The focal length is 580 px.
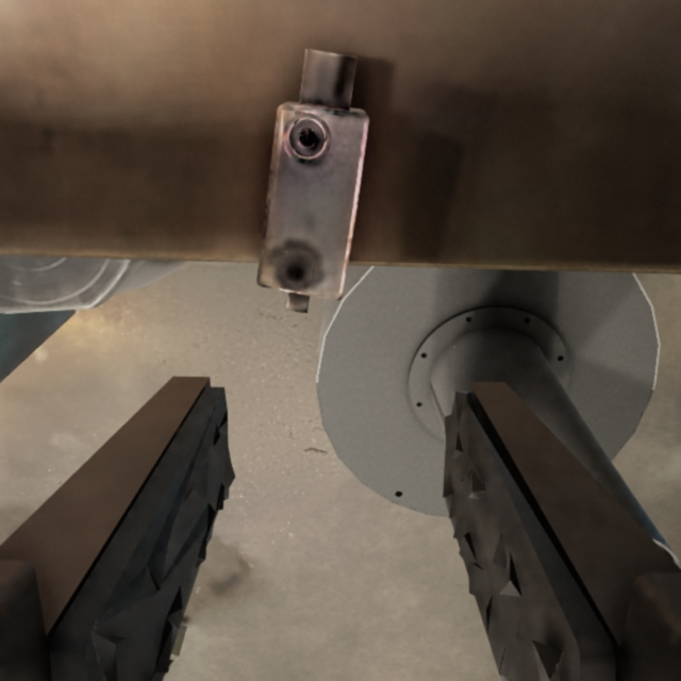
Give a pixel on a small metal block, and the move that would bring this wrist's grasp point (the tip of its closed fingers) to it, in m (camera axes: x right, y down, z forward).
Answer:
[304,211], offset (-0.007, -0.040, 0.051)

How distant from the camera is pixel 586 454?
0.600 metres

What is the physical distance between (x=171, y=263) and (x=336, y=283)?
787mm

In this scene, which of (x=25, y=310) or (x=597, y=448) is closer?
(x=597, y=448)

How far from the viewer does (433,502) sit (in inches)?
40.01

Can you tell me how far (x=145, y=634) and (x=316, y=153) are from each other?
97 millimetres

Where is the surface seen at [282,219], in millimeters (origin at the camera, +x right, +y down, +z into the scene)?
(-12, -26, 122)

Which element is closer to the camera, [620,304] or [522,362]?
[522,362]

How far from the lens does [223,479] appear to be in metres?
0.068

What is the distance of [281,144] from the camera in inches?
4.55

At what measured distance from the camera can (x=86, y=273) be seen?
72.2 centimetres

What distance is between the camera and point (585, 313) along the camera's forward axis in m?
0.866

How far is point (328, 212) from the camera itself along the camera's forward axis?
122mm

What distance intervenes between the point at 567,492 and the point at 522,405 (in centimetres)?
1.7

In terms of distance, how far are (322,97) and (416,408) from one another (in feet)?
2.730

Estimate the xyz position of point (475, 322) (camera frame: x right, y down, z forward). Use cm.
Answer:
(20.1, -2.6, 86.1)

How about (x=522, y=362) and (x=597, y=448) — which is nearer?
(x=597, y=448)

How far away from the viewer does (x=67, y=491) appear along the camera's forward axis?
0.147 feet
